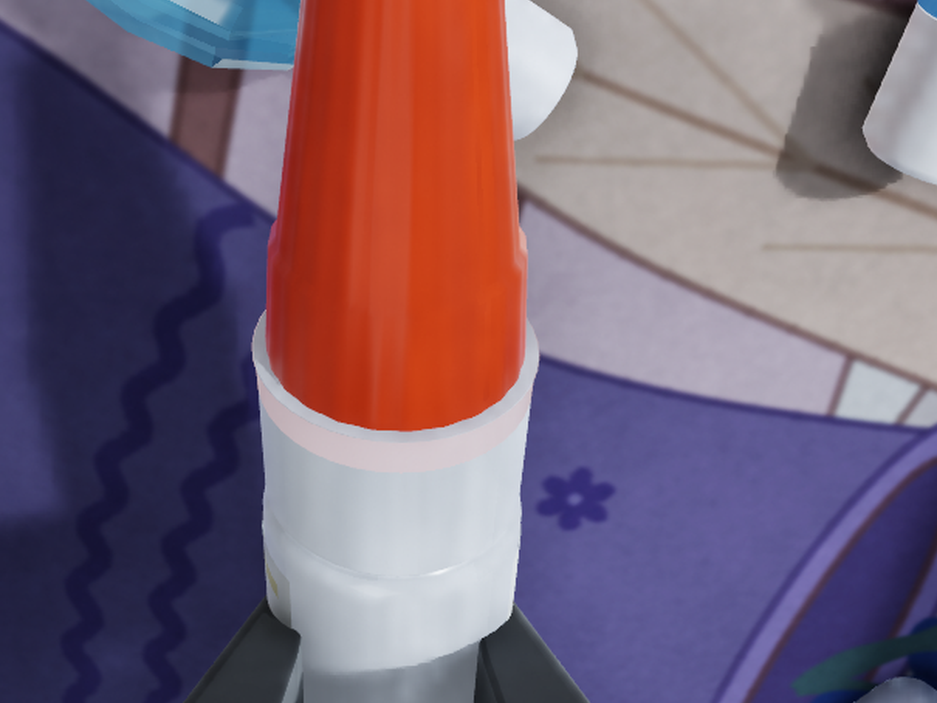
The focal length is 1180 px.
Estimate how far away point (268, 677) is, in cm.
8.4
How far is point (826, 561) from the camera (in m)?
0.15
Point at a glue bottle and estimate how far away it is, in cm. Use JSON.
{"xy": [443, 542], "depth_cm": 8.4}
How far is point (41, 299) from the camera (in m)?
0.14
